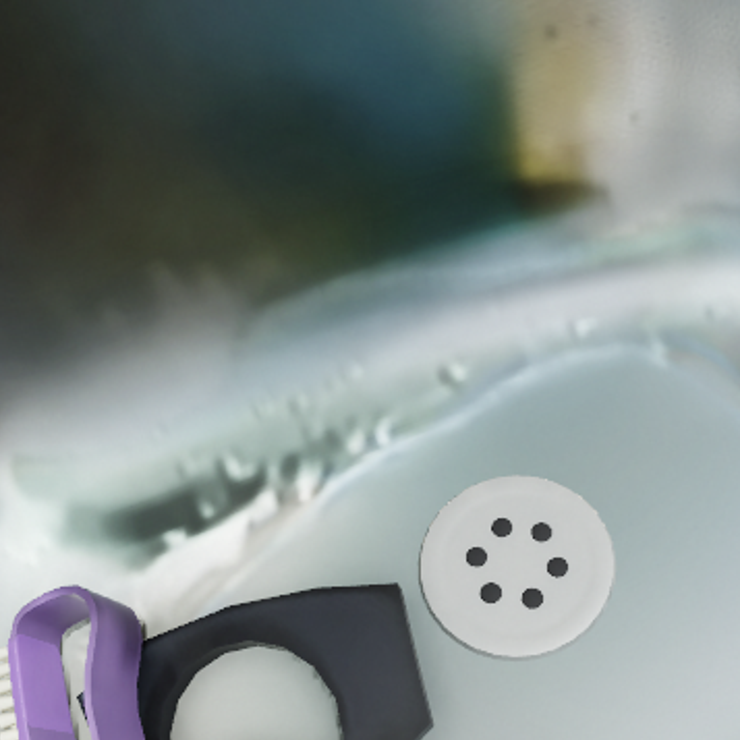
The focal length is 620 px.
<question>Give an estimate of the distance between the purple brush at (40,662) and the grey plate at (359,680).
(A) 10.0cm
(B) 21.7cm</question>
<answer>A</answer>
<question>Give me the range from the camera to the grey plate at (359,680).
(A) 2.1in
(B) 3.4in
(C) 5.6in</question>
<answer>C</answer>
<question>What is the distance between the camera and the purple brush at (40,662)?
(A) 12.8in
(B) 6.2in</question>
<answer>B</answer>
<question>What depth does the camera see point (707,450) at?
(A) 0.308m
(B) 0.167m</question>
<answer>B</answer>
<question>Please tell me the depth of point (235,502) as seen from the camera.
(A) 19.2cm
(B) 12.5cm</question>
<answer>A</answer>
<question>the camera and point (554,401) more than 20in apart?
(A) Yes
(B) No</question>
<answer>B</answer>
